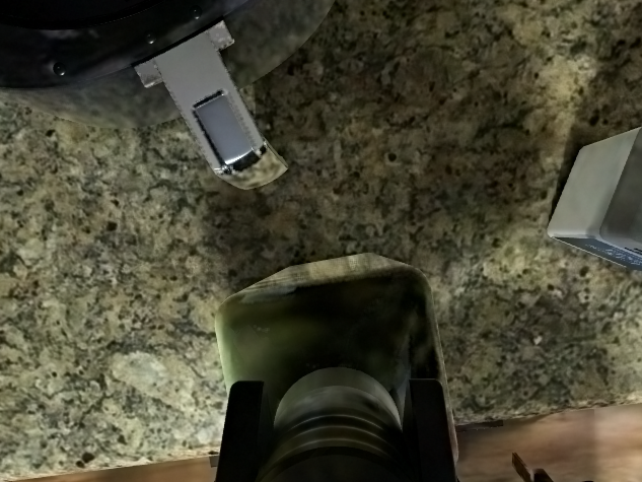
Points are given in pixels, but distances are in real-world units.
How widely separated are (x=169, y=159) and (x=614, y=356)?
0.38 m

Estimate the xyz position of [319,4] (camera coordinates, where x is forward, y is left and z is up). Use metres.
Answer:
(0.351, 0.000, 0.145)

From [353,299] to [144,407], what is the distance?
32.8cm

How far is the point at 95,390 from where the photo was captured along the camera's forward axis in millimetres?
432

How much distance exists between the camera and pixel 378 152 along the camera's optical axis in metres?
0.42

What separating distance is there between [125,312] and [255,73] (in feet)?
0.67

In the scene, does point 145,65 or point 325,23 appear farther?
point 325,23

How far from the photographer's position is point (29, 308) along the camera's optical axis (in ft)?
1.41

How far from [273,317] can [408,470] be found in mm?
77

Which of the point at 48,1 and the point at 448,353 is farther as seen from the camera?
the point at 448,353

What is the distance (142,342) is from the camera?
1.412 feet

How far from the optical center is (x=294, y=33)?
35.4 centimetres

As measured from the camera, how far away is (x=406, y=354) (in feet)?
0.50

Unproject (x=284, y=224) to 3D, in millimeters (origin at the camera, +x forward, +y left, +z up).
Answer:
(426, 28, 12)

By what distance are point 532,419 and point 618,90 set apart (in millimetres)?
1130

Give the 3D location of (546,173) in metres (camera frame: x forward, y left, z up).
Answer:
(0.422, -0.172, 0.051)

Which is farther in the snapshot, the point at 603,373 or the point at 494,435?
the point at 494,435

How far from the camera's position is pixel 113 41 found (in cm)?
26.8

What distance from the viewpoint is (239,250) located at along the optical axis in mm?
427

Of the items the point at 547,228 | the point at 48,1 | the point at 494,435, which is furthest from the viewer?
the point at 494,435

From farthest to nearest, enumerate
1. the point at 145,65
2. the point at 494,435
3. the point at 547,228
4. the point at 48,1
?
the point at 494,435
the point at 547,228
the point at 48,1
the point at 145,65

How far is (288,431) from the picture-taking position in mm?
101

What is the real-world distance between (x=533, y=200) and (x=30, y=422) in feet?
1.40
